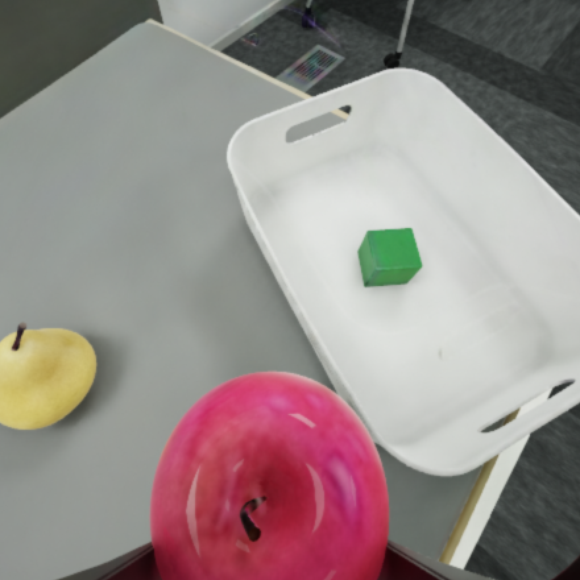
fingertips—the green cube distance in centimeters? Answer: 22.4
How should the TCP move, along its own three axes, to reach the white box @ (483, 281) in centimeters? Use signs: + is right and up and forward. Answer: +19.8, +2.2, +22.9
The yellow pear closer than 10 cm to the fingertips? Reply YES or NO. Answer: NO
